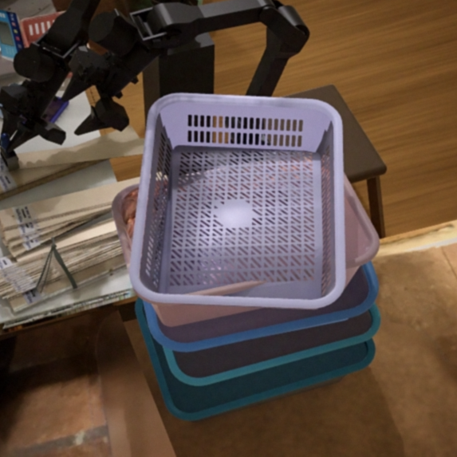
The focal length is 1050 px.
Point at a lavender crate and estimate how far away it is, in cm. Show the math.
Position in the image: (319, 122)
Endpoints: (138, 196), (344, 205)
Apparent size = sqrt((344 - 138)^2 + (205 - 196)^2) = 206 px
Physical size ≈ 34.5 cm
Distance from the camera = focal length * physical size / apparent size = 1050 * 34.5 / 206 = 175.8 cm
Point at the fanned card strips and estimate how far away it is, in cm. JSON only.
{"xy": [26, 214], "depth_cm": 207.3}
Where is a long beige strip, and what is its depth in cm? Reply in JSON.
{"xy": [84, 155], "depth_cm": 219.1}
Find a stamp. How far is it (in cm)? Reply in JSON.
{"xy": [11, 160], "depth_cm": 212.3}
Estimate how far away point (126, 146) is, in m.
2.216
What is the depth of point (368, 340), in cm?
207.6
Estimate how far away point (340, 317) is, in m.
1.895
